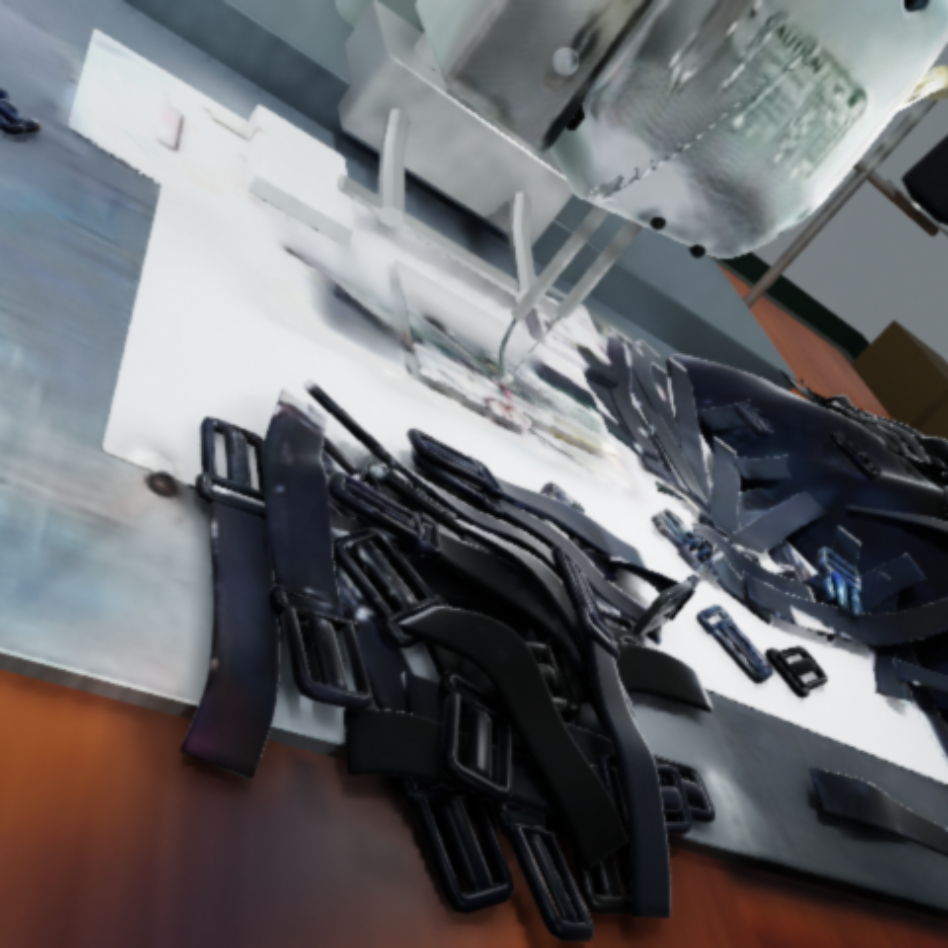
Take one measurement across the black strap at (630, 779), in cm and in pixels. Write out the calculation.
Real size ≈ 12.7 cm
Opposite edges: (583, 573), (662, 917)
Size in pixels = √((662 − 583)² + (917 − 573)²) = 353 px
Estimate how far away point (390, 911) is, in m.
0.271
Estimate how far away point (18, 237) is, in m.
0.368
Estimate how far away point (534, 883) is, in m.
0.294
